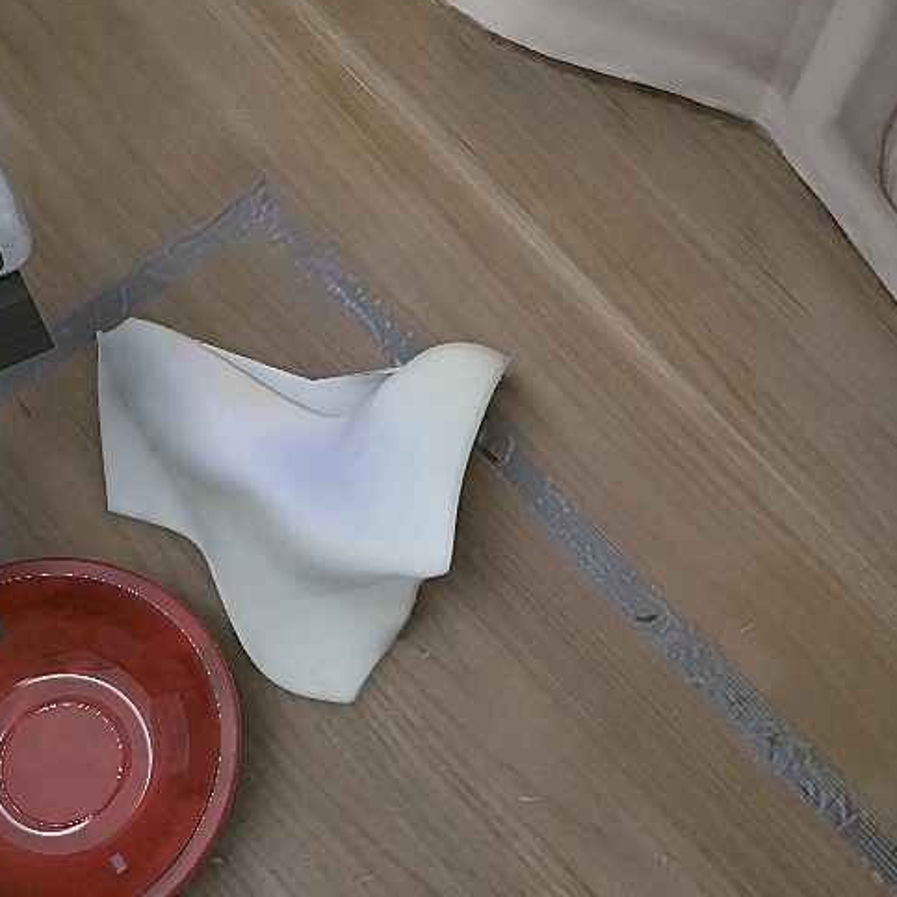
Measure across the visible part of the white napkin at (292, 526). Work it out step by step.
Actual size ≈ 14.6 cm
Opposite edges: (281, 687), (303, 377)
Apparent size = √((303 - 281)² + (687 - 377)²) = 311 px
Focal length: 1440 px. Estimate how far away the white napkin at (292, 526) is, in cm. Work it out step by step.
Depth = focal length × actual size / apparent size = 1440 × 14.6 / 311 = 67.6 cm
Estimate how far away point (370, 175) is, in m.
0.78
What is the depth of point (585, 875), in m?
0.66
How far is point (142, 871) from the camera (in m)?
0.62
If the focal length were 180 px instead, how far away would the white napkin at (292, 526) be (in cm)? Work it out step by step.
Depth = focal length × actual size / apparent size = 180 × 14.6 / 311 = 8.5 cm
